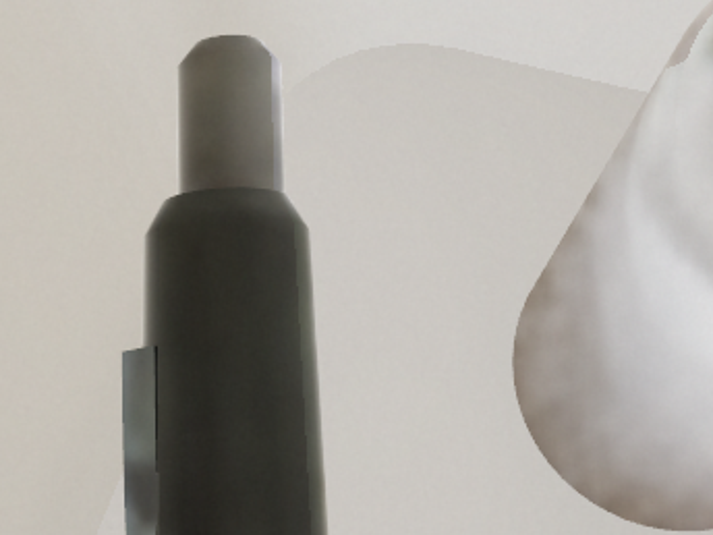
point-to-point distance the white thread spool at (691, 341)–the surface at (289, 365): 7 centimeters
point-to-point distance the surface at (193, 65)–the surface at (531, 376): 13 centimeters
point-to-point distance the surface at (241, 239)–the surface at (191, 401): 1 centimeter
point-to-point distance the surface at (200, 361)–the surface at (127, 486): 1 centimeter
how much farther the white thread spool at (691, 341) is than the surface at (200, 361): 6 centimeters
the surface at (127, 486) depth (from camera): 12 centimeters
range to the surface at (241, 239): 12 centimeters
